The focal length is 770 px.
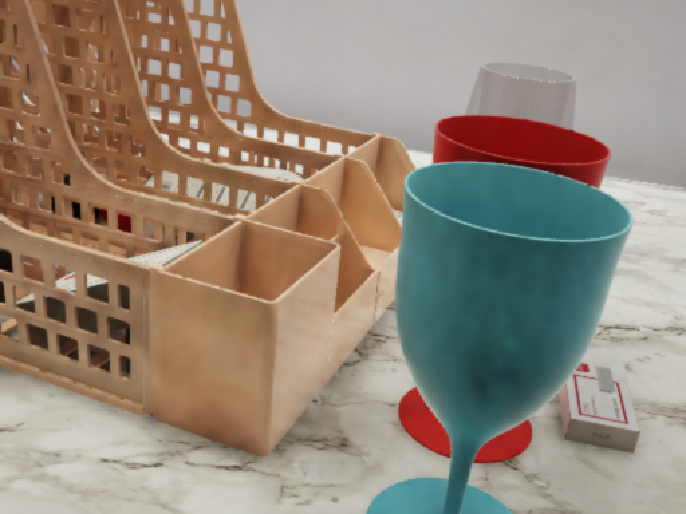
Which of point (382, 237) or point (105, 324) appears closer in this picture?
point (105, 324)

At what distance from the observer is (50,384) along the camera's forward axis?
429mm

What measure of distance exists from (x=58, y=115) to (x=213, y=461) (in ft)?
0.762

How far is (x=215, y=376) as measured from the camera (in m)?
0.382

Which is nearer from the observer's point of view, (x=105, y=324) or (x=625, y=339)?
(x=105, y=324)

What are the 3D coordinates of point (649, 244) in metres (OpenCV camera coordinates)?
(0.292, -0.012, 0.733)

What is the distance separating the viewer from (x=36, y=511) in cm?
34.2

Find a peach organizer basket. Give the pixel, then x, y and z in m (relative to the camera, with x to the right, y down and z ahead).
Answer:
(228, 341), at (-0.055, 0.041, 0.372)

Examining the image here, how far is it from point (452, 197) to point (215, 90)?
0.425 metres

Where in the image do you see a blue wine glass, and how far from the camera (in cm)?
(483,275), 25.8 cm

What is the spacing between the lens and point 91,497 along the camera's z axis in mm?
353

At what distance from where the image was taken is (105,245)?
1.606ft

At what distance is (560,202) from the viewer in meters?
0.318

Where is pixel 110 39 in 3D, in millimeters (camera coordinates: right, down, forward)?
(-160, -150, 530)

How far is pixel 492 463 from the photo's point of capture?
40.6 centimetres

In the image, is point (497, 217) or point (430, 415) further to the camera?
point (430, 415)

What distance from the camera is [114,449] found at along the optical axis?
0.385m

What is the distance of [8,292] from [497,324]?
284 millimetres

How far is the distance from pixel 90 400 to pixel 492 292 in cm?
25.6
